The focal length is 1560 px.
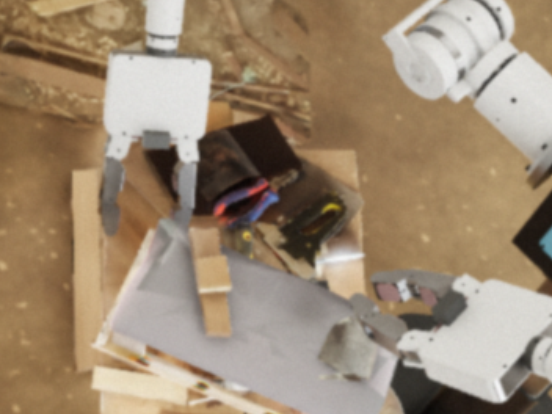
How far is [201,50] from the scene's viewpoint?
3.853 meters

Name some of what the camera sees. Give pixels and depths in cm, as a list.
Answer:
- flat black sheet (256, 135): 266.9 cm
- wooden stool (292, 342): 218.9 cm
- pale wood block (107, 377): 241.6 cm
- long plank (83, 101): 367.8 cm

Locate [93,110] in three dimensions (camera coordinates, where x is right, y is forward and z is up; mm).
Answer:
(-431, 3672, 227)

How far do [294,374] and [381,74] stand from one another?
186.3cm

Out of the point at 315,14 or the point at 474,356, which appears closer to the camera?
the point at 474,356

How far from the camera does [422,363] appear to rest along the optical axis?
194.1cm

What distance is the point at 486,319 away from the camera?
194.4cm

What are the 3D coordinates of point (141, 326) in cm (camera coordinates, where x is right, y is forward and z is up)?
(-18.6, 216.9, -16.7)

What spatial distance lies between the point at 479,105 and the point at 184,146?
457 millimetres

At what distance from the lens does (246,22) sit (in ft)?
12.857

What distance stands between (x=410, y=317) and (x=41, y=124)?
0.994m

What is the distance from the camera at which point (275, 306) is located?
7.248ft

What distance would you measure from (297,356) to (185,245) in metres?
0.225

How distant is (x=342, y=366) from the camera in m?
2.184

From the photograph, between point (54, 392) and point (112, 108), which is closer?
point (112, 108)

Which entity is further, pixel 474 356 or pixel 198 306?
pixel 198 306

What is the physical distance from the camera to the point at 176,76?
7.765ft

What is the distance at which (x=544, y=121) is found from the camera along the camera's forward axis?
91.11 inches
